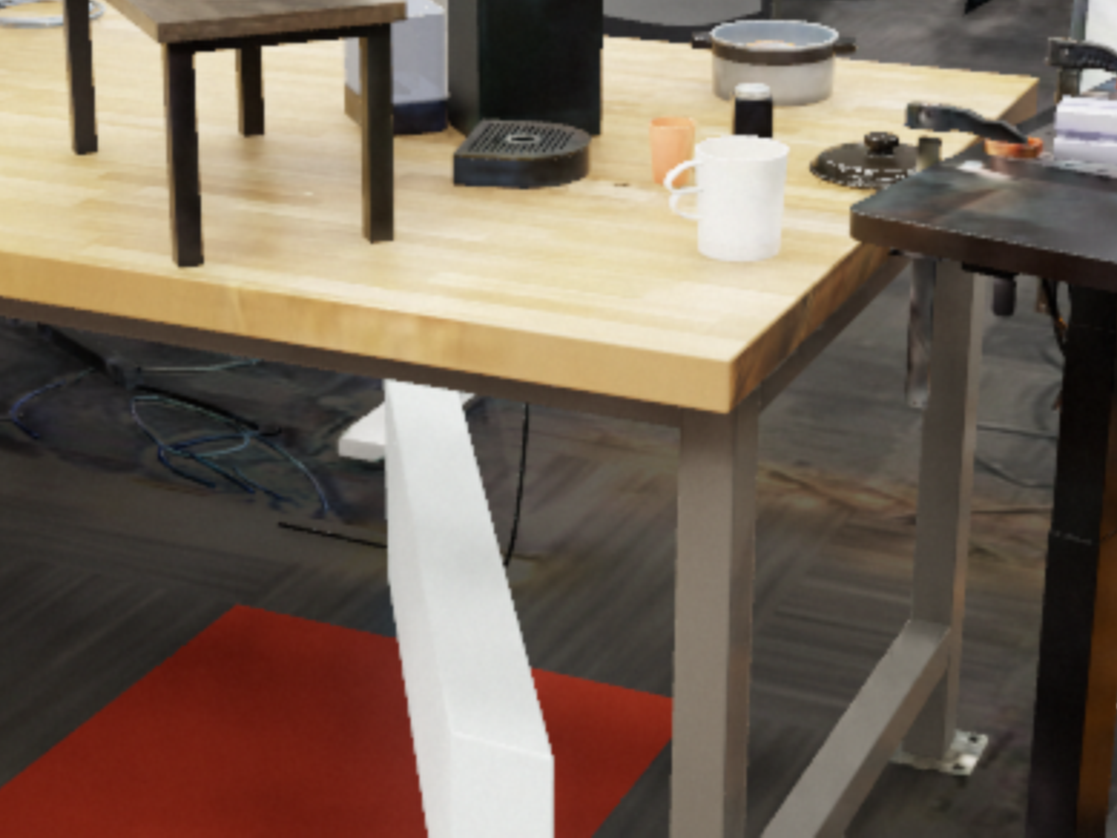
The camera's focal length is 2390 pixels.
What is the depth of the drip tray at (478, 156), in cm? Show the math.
Actual span ~ 12.1 cm
Opposite edges: (454, 154), (591, 154)
Span in pixels = 591 - 454 = 137 px
Depth = focal length * actual span / span in pixels = 2390 * 12.1 / 137 = 211.1 cm
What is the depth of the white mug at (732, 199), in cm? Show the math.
Actual span ~ 8.9 cm
Opposite edges: (669, 199), (783, 199)
Span in pixels = 783 - 669 = 114 px
Depth = focal length * actual span / span in pixels = 2390 * 8.9 / 114 = 186.6 cm
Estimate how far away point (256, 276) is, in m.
1.841
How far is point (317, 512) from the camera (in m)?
3.231
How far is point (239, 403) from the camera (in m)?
3.615
